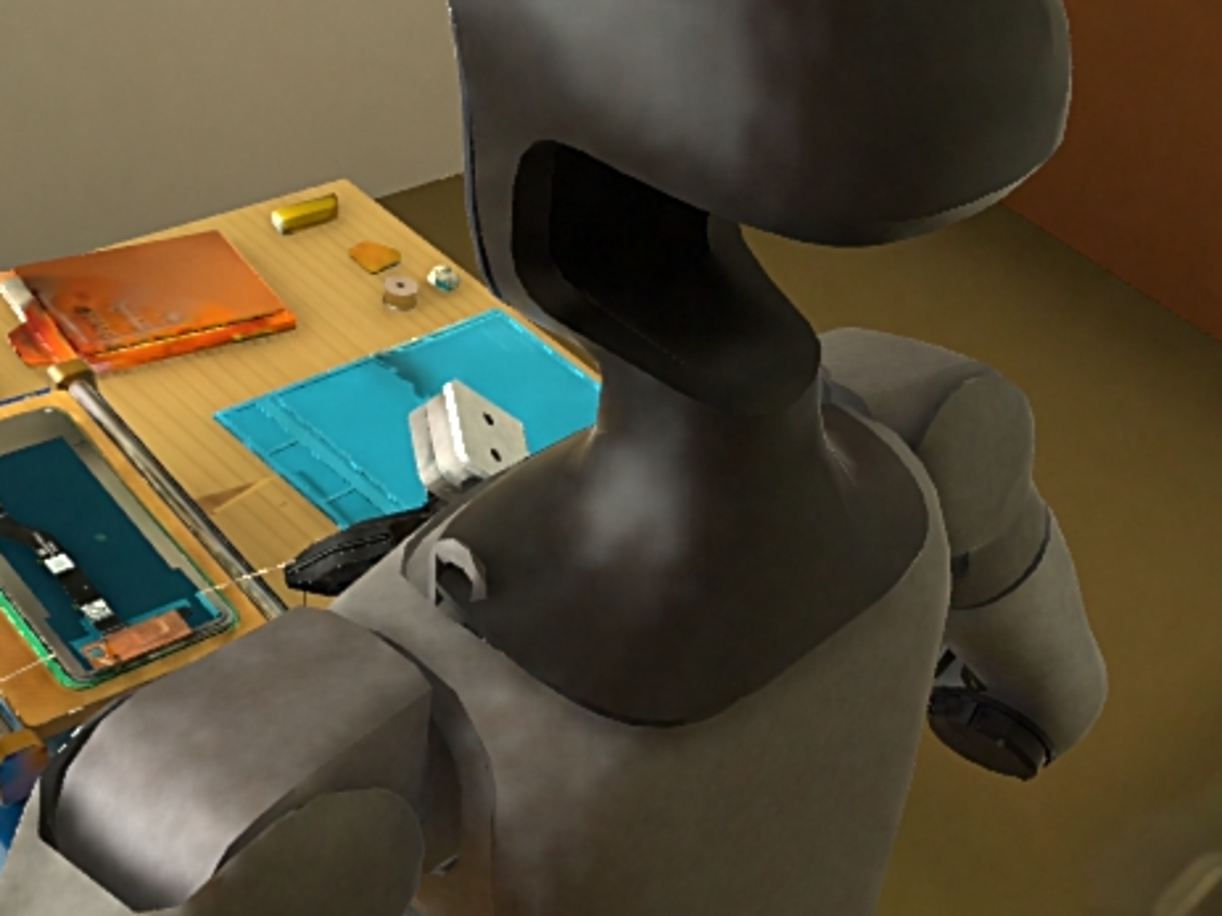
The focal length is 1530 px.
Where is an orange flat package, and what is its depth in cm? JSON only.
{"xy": [69, 320], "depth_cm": 92.8}
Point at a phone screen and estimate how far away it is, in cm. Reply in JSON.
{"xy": [54, 523], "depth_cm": 68.1}
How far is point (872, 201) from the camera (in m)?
0.301
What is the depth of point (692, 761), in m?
0.419
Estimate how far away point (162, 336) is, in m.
0.941
